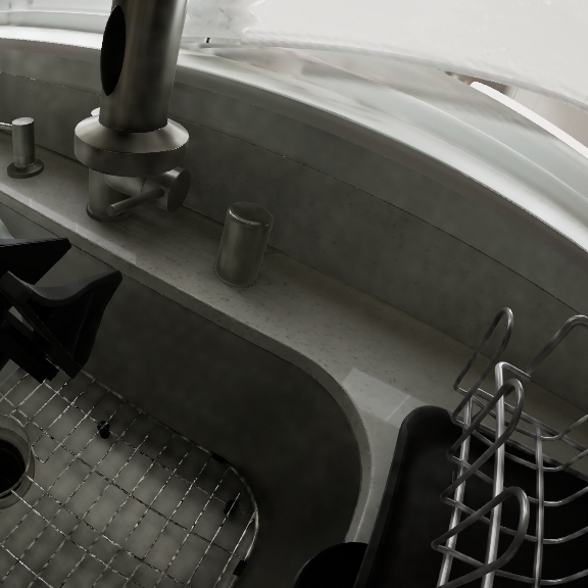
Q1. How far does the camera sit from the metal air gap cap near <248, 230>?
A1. 33.0 centimetres

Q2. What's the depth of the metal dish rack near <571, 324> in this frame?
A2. 16.1 centimetres

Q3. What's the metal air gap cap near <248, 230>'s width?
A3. 4.1 centimetres

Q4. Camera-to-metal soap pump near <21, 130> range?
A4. 39.6 centimetres

